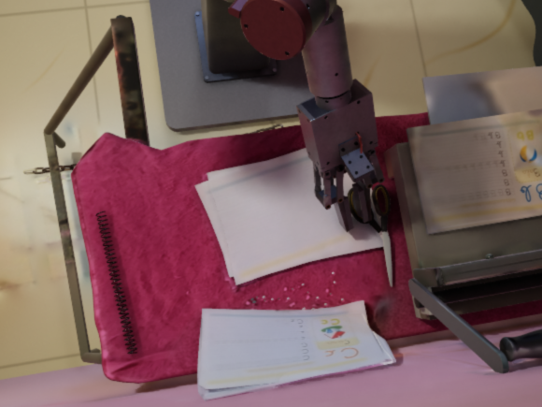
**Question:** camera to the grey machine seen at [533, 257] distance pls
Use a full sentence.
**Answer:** The grey machine seen at [533, 257] sits 741 mm from the camera.

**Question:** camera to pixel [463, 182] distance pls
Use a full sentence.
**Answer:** Pixel [463, 182] sits 820 mm from the camera.

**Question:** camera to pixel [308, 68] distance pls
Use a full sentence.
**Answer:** Pixel [308, 68] sits 649 mm from the camera.

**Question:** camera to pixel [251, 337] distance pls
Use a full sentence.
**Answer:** Pixel [251, 337] sits 775 mm from the camera.

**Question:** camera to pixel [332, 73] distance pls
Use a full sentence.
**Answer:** Pixel [332, 73] sits 641 mm from the camera.

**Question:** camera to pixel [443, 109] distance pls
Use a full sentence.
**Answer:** Pixel [443, 109] sits 892 mm from the camera.

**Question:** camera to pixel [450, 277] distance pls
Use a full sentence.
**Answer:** The z-distance from the camera to pixel [450, 277] is 728 mm.

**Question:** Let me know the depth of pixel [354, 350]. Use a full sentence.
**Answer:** In this image, the depth of pixel [354, 350] is roughly 733 mm.

